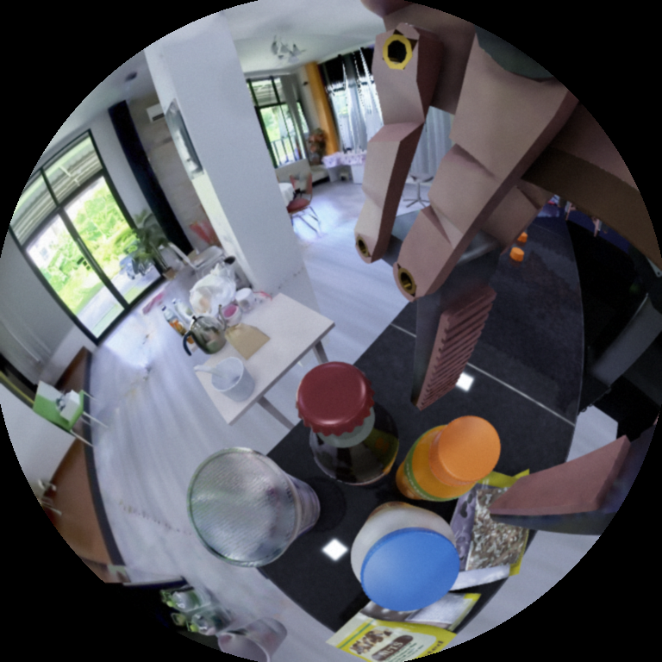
(1) I need to know if the point at (385, 390) is closer than 0.6 meters to the camera.
Solution: yep
(2) Can you tell if the beige bag at (246, 338) is more than 2 meters away from the camera?
Solution: nope
(3) What's the camera depth reading for the steel kettle at (205, 331)? (Unit: m) Leave out the unit.
Solution: 0.899
